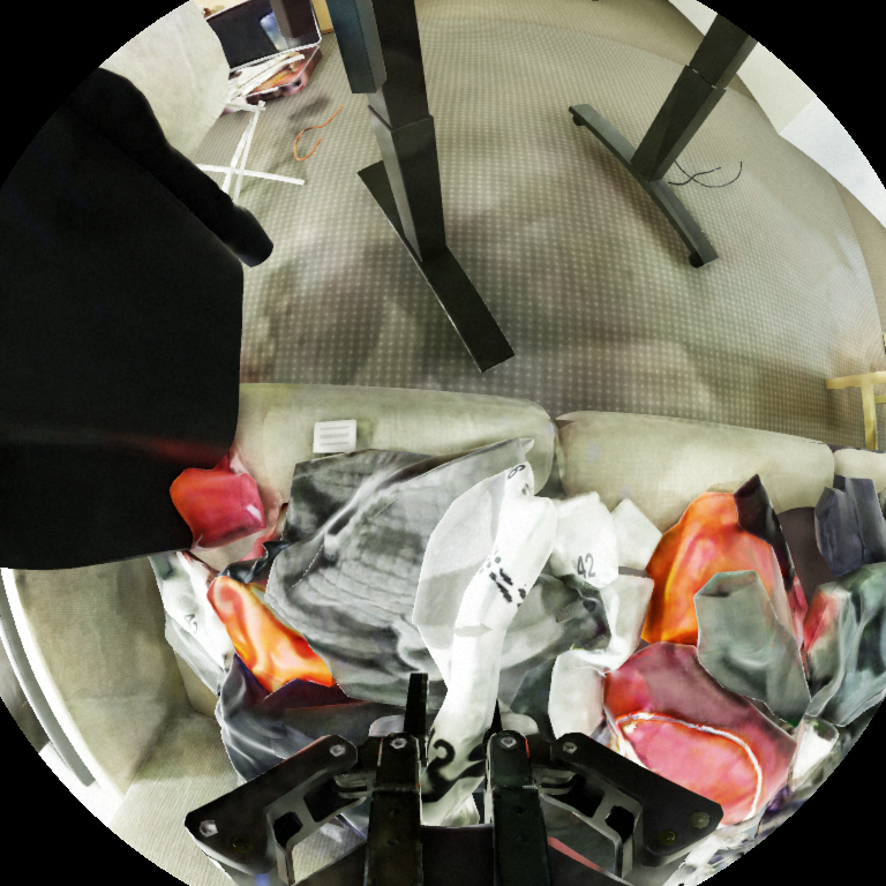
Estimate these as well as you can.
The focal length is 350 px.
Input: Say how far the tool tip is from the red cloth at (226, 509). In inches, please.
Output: About 11.9 inches
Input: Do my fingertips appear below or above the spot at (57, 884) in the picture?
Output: Above
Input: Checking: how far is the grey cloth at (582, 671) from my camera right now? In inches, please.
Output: About 11.3 inches
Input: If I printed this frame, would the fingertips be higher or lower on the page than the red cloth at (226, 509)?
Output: Lower
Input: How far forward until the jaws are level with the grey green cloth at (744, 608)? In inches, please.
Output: About 2.0 inches
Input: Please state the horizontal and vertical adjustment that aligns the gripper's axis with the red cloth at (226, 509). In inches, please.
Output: Left by 9.0 inches, up by 1.3 inches
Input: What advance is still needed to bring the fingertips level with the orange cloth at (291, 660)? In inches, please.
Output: About 4.3 inches
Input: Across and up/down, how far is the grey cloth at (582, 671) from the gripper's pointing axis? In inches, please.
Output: Right by 5.5 inches, down by 5.2 inches
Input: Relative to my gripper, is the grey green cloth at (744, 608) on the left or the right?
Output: Right
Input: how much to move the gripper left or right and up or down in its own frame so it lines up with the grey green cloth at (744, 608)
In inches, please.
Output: Right by 8.8 inches, down by 0.8 inches
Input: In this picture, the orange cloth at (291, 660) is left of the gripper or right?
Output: Left
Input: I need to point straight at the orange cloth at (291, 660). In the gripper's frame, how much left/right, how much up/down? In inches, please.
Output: Left by 5.0 inches, down by 2.9 inches
